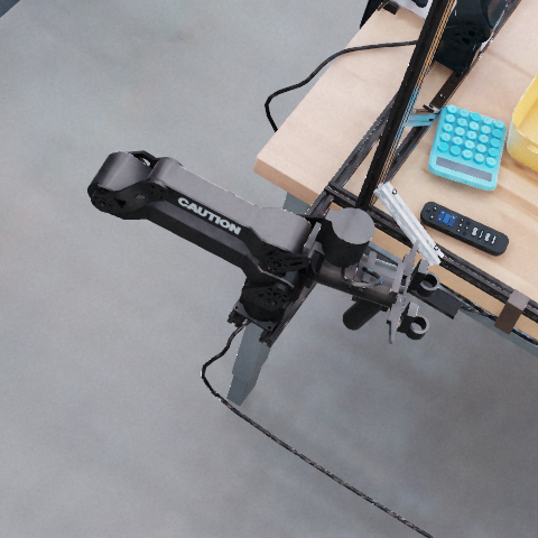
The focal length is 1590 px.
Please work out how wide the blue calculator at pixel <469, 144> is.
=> The width across the blue calculator at pixel <469, 144> works out to 0.4 feet.
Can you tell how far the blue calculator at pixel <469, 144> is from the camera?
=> The photo places the blue calculator at pixel <469, 144> at a depth of 8.3 feet.
